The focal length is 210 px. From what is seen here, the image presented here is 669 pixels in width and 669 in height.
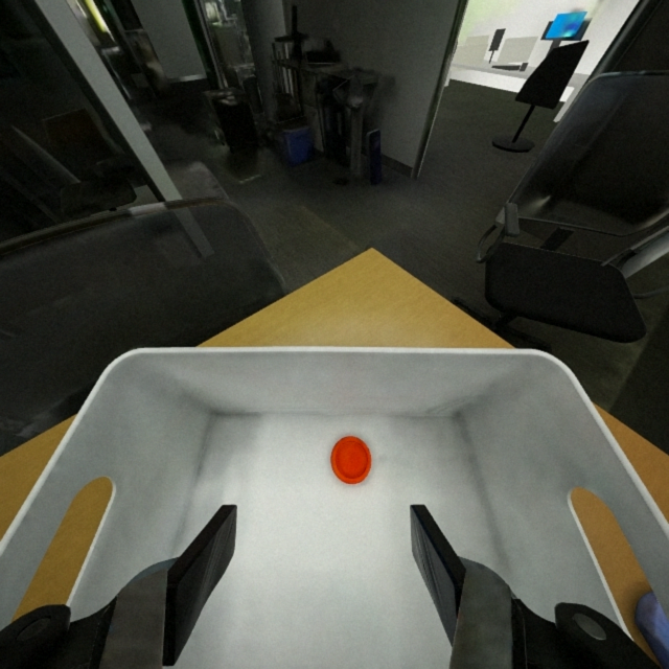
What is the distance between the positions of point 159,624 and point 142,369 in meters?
0.204

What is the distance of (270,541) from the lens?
23.2cm

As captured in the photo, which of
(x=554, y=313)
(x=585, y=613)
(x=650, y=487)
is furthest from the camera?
(x=554, y=313)

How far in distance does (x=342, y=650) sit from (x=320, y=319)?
37.9 centimetres

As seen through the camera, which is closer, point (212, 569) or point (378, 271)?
point (212, 569)

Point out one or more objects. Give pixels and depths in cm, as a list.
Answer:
- chair (589, 181): 86.2 cm

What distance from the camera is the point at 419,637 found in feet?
0.645

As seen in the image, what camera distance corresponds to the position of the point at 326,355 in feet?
0.598

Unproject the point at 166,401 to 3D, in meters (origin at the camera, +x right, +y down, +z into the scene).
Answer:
(-0.182, 0.073, 0.226)

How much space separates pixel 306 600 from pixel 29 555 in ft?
0.731

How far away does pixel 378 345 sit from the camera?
359 mm

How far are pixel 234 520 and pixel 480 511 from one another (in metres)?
0.288

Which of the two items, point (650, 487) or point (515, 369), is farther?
point (650, 487)

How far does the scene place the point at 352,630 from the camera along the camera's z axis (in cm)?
19.9

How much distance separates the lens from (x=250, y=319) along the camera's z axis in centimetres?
39.1

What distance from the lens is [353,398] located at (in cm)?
25.9

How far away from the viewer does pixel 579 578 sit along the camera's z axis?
0.157 metres

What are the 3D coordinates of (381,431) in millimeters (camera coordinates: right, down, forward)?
(64, 134, 288)
